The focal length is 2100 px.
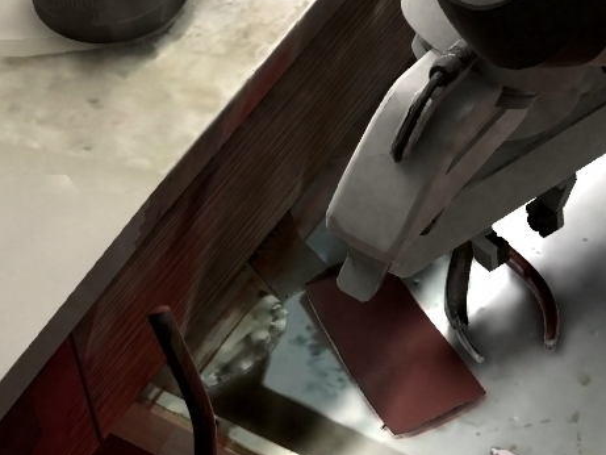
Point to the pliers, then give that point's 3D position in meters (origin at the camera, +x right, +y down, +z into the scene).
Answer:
(459, 322), at (0.093, 0.057, 1.252)

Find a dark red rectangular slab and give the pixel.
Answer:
[433,376]

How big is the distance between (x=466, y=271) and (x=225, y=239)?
0.17 m

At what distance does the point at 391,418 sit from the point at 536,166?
0.17 meters

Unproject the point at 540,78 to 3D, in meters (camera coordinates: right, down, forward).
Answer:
(0.102, -0.064, 0.903)

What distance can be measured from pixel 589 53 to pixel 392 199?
13.4 cm

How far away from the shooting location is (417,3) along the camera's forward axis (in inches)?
35.91

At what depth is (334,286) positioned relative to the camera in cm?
127.2

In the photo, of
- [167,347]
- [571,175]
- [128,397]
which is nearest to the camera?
[167,347]

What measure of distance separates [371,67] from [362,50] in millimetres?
24

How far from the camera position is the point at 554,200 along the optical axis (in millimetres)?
1254

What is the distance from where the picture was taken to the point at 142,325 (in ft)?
3.72

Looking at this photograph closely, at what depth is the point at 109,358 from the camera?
3.656 ft

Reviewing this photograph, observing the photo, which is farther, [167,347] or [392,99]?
[167,347]

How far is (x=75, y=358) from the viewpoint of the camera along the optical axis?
1.09 metres

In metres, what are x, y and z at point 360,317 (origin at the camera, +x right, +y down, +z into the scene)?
(0.035, 0.054, 1.260)

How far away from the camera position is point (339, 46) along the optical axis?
1.22 metres

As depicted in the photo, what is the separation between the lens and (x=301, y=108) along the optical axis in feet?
3.94

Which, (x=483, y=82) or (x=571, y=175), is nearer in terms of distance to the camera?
(x=483, y=82)
